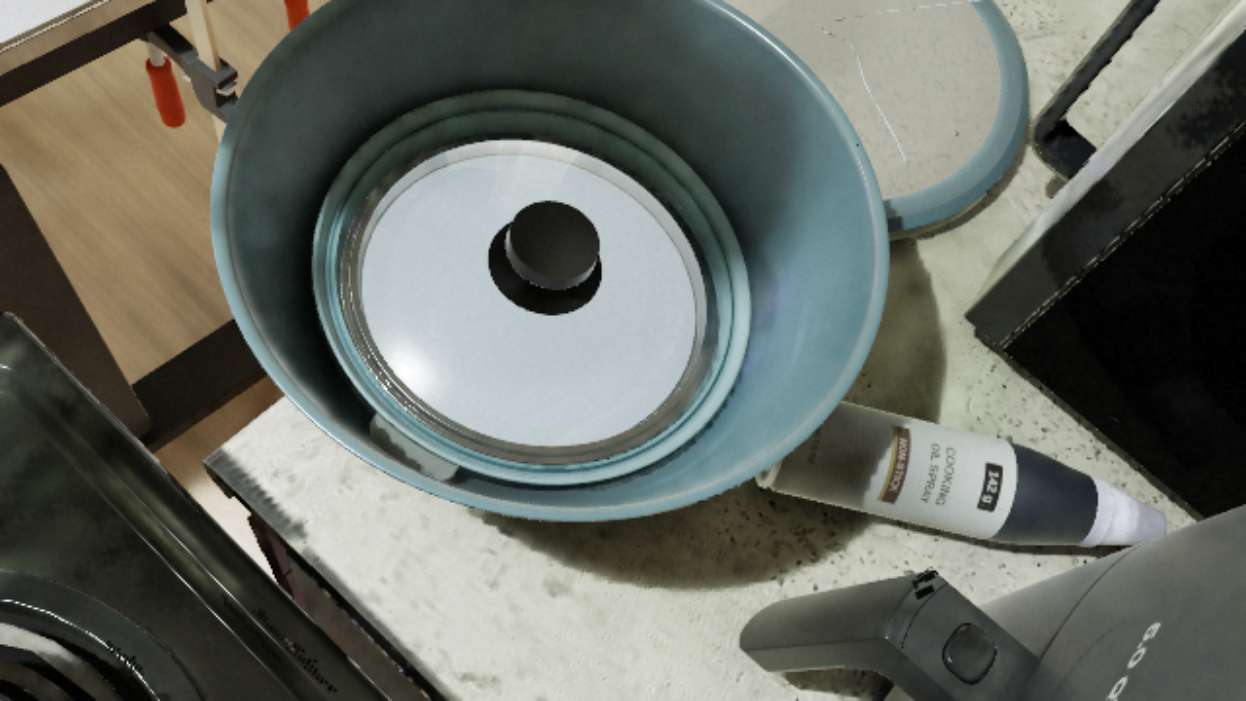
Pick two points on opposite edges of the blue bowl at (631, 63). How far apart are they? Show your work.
Actual size: about 29.3 cm
Opposite edges: (216, 260), (889, 260)
Size in pixels = 889 - 216 = 673 px
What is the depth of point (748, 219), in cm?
57.3
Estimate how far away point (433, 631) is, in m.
0.500
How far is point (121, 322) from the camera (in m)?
1.444
